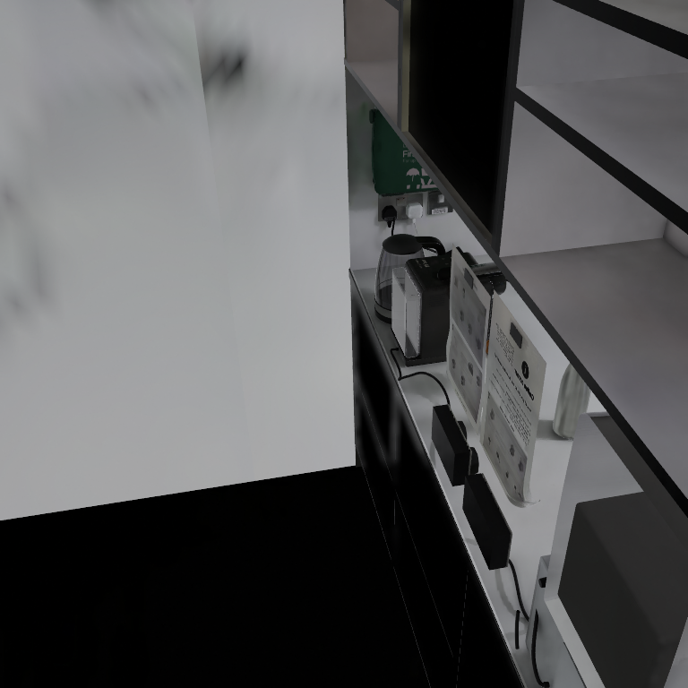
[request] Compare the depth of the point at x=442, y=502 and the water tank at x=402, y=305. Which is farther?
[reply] My answer is the water tank at x=402, y=305.
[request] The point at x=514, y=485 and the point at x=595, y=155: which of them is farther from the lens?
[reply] The point at x=514, y=485 is the more distant one.
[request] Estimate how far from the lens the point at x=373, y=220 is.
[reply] Close to 2.43 m.
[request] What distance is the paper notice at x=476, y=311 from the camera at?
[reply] Roughly 1.27 m.
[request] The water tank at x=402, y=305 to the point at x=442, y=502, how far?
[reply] Roughly 0.56 m.
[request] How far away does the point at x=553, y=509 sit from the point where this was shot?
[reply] 1.61 m.
